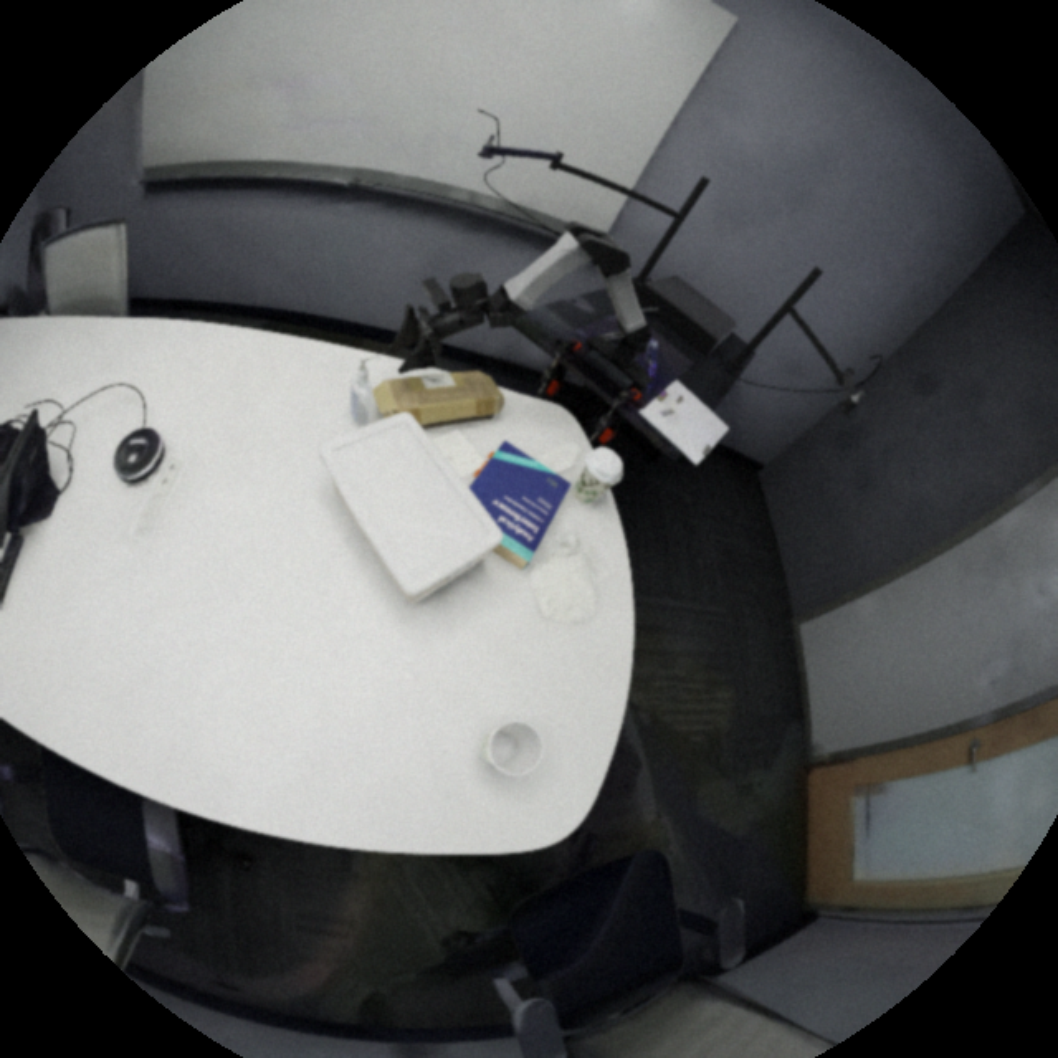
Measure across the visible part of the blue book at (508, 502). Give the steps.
Actual size: about 18.1 cm
Edge pixels: (474, 480), (547, 527)
Apparent size = sqrt((547 - 474)^2 + (527 - 480)^2) = 87 px
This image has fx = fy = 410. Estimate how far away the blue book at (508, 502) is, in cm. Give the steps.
Depth = focal length * actual size / apparent size = 410 * 18.1 / 87 = 85.3 cm
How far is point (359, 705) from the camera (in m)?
0.61
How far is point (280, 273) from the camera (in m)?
1.58
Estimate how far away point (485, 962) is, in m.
0.86
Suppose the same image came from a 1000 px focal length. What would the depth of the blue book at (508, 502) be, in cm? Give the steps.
Depth = focal length * actual size / apparent size = 1000 * 18.1 / 87 = 208.0 cm
